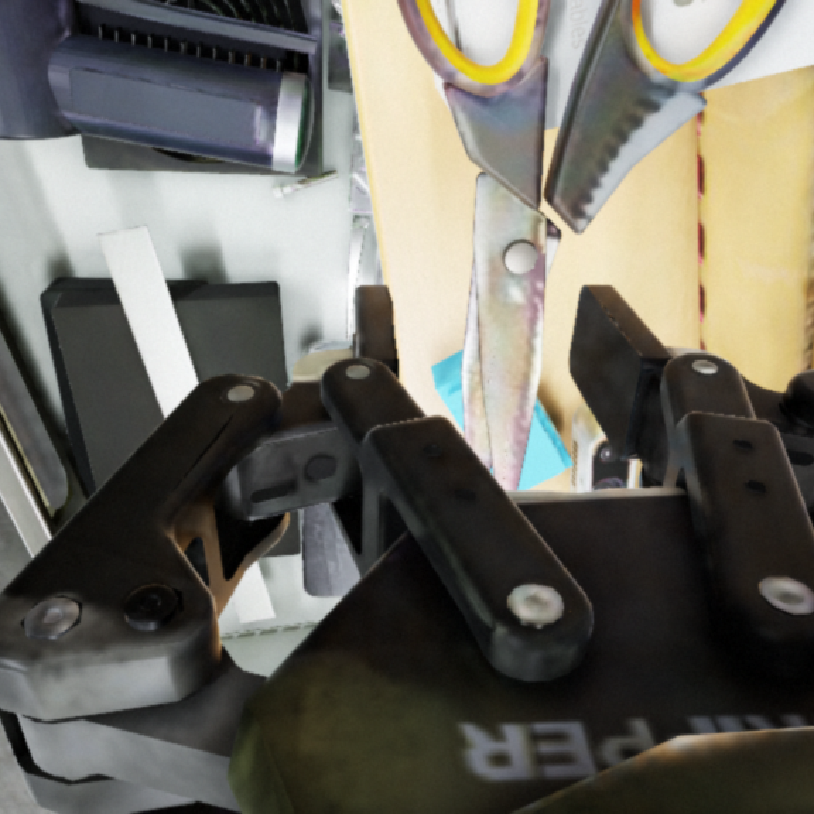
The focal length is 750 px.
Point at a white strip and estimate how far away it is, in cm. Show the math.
Position in the image: (143, 308)
Endpoints: (130, 326), (175, 311)
Span in pixels = sqrt((175 - 130)^2 + (326 - 311)^2) = 47 px
Physical span ≈ 2.6 cm
Distance = focal length * physical span / span in pixels = 750 * 2.6 / 47 = 41.5 cm
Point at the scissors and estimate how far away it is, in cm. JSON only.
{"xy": [496, 382], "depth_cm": 20.8}
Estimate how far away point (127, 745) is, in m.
0.076
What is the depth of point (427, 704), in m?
0.071
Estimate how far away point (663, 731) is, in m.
0.069
